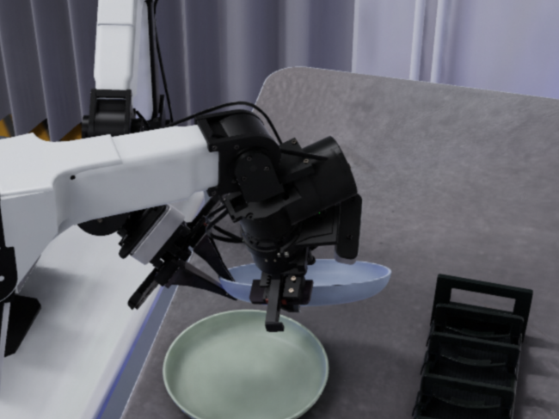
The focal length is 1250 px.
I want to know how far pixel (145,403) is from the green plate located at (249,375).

0.13 m

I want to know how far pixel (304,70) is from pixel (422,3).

0.70 m

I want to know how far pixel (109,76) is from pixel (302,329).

0.40 m

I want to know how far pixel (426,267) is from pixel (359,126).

0.33 m

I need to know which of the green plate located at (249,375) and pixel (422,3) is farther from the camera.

pixel (422,3)

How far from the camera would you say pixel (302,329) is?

1.53 m

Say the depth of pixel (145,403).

1.47 m

